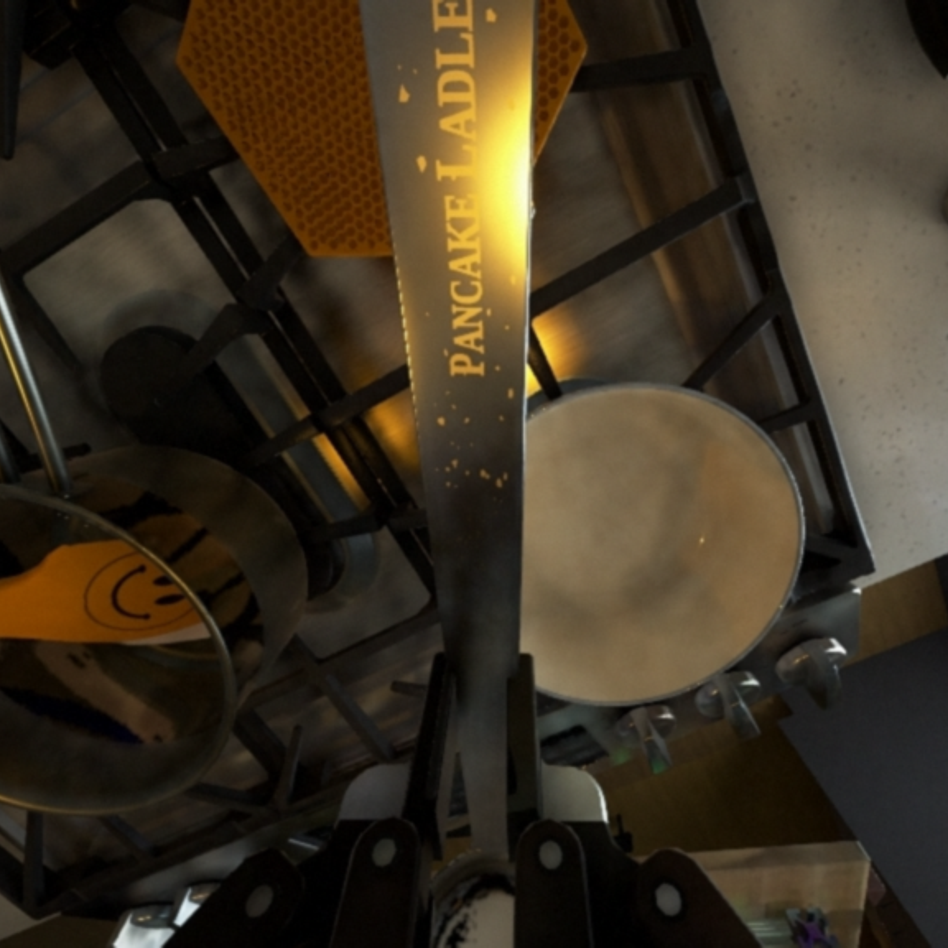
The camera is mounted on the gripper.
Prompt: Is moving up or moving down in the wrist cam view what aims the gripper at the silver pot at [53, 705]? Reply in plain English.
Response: For the fingers to point right at the silver pot at [53, 705], the wrist-cam view says move down.

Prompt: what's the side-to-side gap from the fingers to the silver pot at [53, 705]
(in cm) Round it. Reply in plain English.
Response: Centering the tool tip on the silver pot at [53, 705] calls for a sideways translation of 25 centimetres left.

